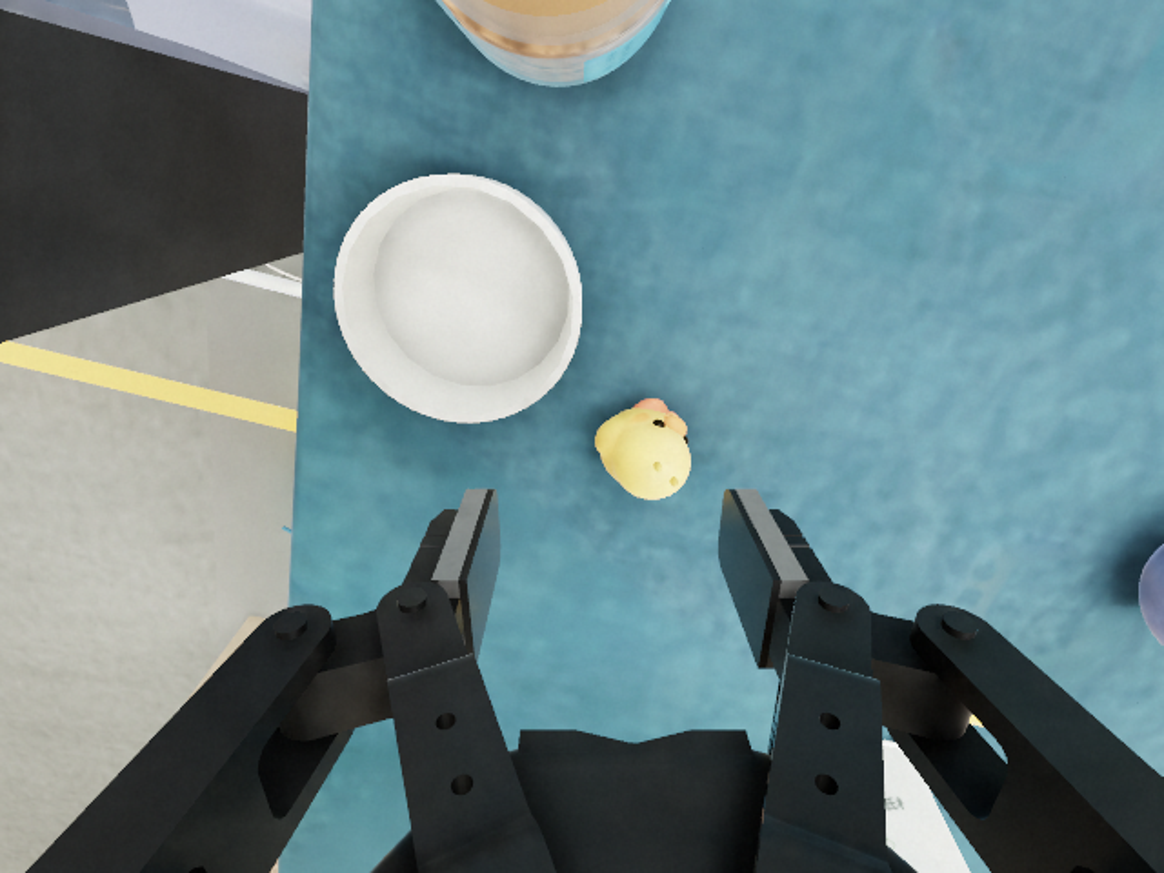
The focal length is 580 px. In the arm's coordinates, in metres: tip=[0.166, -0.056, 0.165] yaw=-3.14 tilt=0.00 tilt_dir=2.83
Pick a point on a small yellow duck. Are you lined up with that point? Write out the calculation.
Small yellow duck: pixel (650, 446)
Going straight down, the gripper lands at: (600, 400)
Offset right in the picture ~ 0.016 m
Offset up in the picture ~ -0.007 m
Picture right, in the arm's axes = (cos(yaw), sin(yaw)) = (cos(-3.14), sin(-3.14)) = (-1.000, -0.002)
Picture up, in the arm's axes = (-sin(yaw), cos(yaw)) = (0.002, -1.000)
Move = offset right * picture right + offset up * picture up = 0.016 * (-1.000, -0.002) + (-0.007) * (0.002, -1.000) = (-0.016, 0.007) m
Target = tip + move = (0.166, -0.056) + (-0.016, 0.007) = (0.150, -0.049) m
Distance to move = sqrt((-0.016)**2 + 0.007**2) = 0.017 m
Lined up (within 0.02 m)? 0.017 < 0.02, so yes
